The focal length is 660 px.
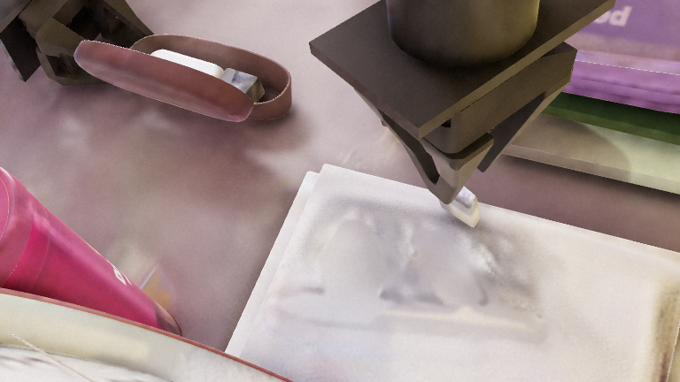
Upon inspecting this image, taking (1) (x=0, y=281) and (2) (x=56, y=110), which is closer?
(1) (x=0, y=281)

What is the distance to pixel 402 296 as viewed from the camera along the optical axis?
1.102 ft

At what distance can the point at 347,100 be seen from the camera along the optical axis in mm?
468

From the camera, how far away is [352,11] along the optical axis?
520mm

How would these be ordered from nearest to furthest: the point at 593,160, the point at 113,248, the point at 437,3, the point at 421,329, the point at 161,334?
the point at 437,3, the point at 161,334, the point at 421,329, the point at 593,160, the point at 113,248

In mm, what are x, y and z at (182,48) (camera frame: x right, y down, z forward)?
(-124, -113, 523)

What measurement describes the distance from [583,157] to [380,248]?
4.97 inches

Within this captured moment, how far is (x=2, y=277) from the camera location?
261 millimetres

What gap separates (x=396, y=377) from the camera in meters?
0.314

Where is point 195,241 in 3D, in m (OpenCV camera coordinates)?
(-0.095, 0.033, 0.434)

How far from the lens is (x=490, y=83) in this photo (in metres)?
0.238

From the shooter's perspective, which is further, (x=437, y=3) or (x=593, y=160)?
(x=593, y=160)

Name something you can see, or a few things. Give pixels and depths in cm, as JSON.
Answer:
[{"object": "brown glasses case", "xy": [134, 63], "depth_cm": 43.3}]

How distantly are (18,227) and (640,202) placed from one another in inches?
12.28

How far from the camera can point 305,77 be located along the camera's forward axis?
0.492m

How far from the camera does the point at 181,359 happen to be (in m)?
0.302

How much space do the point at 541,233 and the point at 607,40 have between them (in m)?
0.101

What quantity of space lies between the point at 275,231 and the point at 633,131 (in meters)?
0.216
